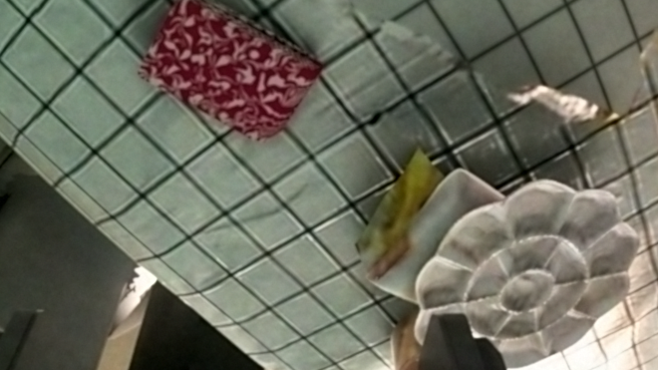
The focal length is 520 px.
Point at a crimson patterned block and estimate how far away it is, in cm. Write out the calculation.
Pixel: (187, 61)
Endpoints: (158, 31), (295, 107)
Apparent size = √((295 − 158)² + (107 − 31)²) = 157 px
Real size ≈ 9.2 cm
Distance from the camera = focal length × real size ÷ apparent size = 520 × 9.2 ÷ 157 = 30.5 cm
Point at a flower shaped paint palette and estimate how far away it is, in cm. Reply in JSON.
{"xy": [535, 305], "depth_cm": 34.8}
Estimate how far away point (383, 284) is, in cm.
36.2
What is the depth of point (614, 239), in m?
0.32
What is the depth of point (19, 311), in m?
0.10
